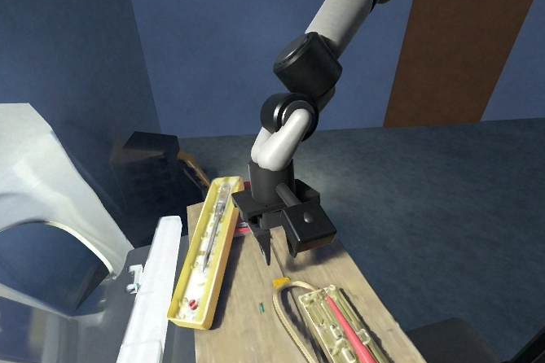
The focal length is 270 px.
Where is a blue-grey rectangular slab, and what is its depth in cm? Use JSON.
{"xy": [33, 329], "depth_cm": 35.2}
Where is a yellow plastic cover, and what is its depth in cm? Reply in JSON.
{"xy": [193, 273], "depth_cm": 41.6}
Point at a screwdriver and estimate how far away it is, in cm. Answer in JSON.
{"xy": [217, 219], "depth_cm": 48.3}
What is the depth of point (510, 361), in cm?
56.6
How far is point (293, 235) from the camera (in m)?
0.252
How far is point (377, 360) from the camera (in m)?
0.296
